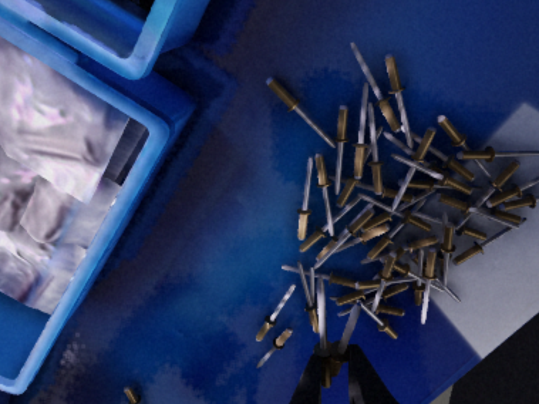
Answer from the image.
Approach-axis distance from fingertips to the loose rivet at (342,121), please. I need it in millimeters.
approx. 57 mm
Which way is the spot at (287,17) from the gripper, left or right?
left
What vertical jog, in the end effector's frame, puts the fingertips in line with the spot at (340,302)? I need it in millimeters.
down: 22 mm
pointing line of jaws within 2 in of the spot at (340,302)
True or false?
true
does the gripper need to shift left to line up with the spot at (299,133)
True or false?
true
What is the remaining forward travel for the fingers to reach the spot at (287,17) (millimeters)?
approx. 60 mm
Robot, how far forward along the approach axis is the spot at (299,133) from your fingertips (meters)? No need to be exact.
approx. 0.06 m
